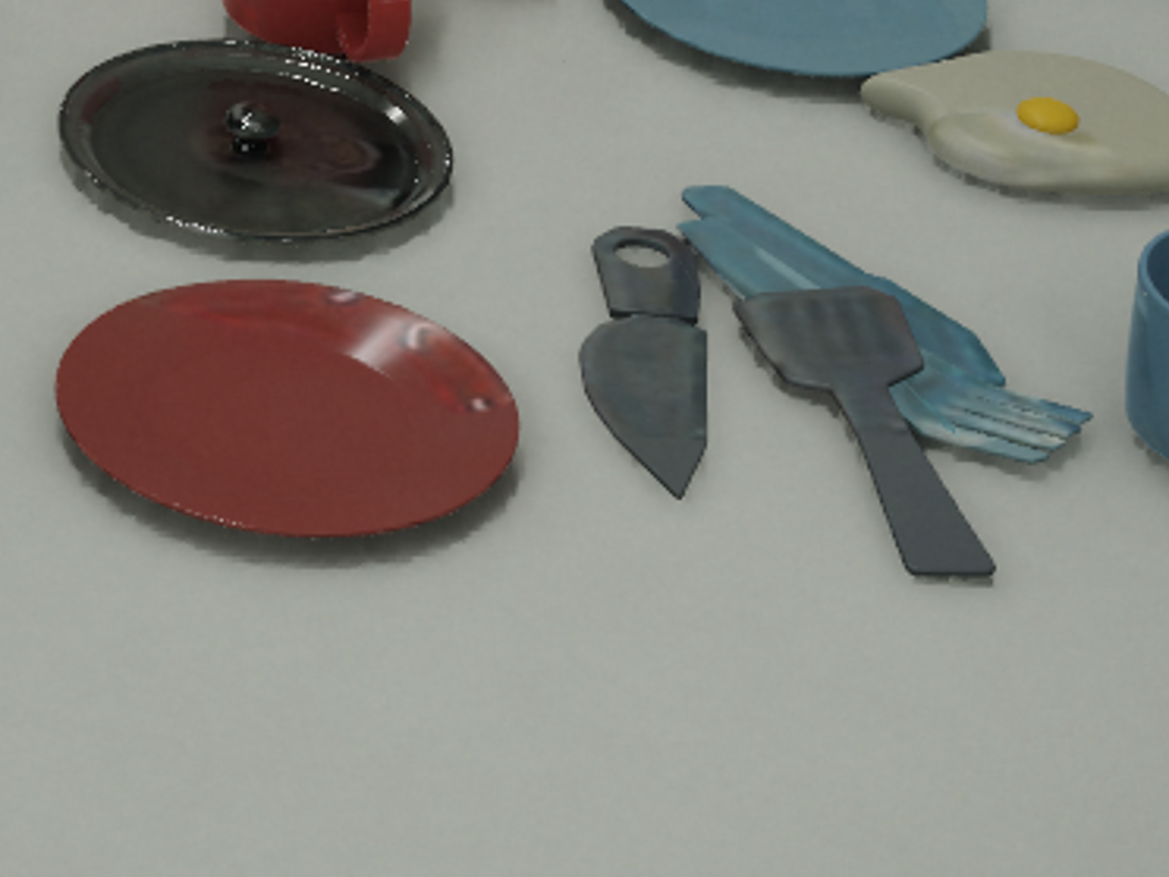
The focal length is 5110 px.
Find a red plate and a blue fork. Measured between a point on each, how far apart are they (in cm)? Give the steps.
Red plate: at (318, 438), depth: about 115.3 cm
Blue fork: at (950, 407), depth: about 119.8 cm
Difference across the image: about 14.6 cm
Depth difference = 119.8 - 115.3 = 4.5 cm
Distance = sqrt(difference across the image^2 + depth difference^2) = sqrt(14.6^2 + 4.5^2) = 15.3 cm
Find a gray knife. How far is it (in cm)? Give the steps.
Pixel: (652, 381)
Opposite edges: (579, 363), (706, 363)
Apparent span = 706 - 579 = 127 px
True span: about 3.1 cm
Distance = focal length * true span / apparent span = 5110 * 3.1 / 127 = 124.7 cm
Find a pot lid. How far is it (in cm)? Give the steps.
Pixel: (130, 130)
Opposite edges: (56, 117), (452, 166)
Apparent span = sqrt((452 - 56)^2 + (166 - 117)^2) = 399 px
True span: about 9.8 cm
Distance = focal length * true span / apparent span = 5110 * 9.8 / 399 = 125.5 cm
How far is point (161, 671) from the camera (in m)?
1.076
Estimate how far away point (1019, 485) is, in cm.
118.3
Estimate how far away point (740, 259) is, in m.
1.241
